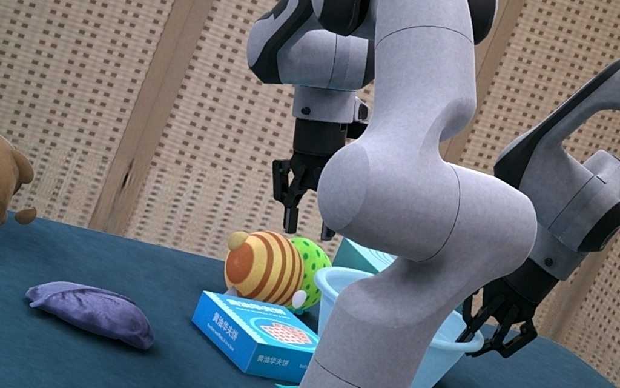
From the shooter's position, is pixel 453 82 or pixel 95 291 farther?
pixel 95 291

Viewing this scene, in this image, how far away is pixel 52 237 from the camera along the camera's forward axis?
2.595 m

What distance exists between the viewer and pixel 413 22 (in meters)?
1.998

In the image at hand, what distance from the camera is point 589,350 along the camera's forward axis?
361.0 cm

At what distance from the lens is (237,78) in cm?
332.8

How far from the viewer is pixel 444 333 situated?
265.5 cm

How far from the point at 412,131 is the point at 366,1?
24.1cm

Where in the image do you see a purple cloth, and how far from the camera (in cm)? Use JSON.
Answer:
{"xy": [116, 324], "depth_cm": 223.9}

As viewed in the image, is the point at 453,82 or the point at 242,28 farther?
the point at 242,28

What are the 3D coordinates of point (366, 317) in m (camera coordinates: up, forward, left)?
(-0.130, 1.932, -0.059)

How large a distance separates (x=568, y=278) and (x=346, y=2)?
1.703m

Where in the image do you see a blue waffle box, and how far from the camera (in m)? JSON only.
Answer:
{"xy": [267, 334], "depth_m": 2.383}

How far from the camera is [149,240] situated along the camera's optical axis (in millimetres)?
3391

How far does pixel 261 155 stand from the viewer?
11.011ft

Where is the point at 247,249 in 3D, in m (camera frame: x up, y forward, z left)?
(-0.077, 2.579, 0.087)

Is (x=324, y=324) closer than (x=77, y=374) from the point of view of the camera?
No

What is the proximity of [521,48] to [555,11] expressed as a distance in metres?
0.093

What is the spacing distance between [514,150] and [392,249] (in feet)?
1.847

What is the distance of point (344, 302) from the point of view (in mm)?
1955
